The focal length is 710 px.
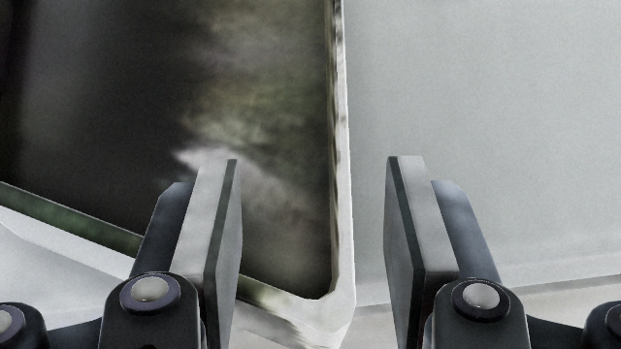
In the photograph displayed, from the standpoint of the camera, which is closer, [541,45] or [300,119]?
[300,119]

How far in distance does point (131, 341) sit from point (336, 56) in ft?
0.362

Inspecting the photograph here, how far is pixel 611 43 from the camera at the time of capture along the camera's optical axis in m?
0.244

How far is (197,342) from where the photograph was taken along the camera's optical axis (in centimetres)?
8.5

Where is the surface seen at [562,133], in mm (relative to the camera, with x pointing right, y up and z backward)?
(82, 13, -230)

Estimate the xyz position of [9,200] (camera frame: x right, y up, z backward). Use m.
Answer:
(-0.073, -0.006, -0.172)

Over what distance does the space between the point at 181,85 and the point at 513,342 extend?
0.135 meters

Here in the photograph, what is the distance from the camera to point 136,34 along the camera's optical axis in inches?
8.11

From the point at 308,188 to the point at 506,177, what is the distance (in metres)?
0.075

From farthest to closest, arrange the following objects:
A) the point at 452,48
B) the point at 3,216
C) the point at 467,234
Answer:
1. the point at 452,48
2. the point at 3,216
3. the point at 467,234

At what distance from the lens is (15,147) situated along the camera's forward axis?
0.196 meters

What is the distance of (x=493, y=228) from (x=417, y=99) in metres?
0.050

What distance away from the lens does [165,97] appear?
197 mm

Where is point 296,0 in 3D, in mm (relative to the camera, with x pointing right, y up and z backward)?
(-4, 51, -205)

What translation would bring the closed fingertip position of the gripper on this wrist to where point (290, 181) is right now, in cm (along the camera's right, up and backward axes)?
(-0.6, 0.3, -4.7)

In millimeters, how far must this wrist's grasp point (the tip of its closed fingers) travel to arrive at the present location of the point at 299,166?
49

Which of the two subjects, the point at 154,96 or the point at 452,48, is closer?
the point at 154,96

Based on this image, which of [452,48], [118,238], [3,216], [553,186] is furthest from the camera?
[452,48]

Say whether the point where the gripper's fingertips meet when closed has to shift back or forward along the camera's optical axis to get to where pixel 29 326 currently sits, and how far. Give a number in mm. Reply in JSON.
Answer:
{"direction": "back", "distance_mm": 50}

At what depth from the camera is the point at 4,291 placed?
0.211 metres

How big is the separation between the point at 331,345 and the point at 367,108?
90mm

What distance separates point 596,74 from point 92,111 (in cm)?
16.4

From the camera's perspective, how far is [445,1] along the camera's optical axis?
0.253 meters

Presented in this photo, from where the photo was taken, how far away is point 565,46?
24.4 centimetres

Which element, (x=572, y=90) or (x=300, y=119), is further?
(x=572, y=90)

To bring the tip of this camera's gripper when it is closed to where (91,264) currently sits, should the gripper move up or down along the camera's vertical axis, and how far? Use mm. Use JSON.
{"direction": "down", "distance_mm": 21}

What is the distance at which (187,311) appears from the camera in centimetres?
8.9
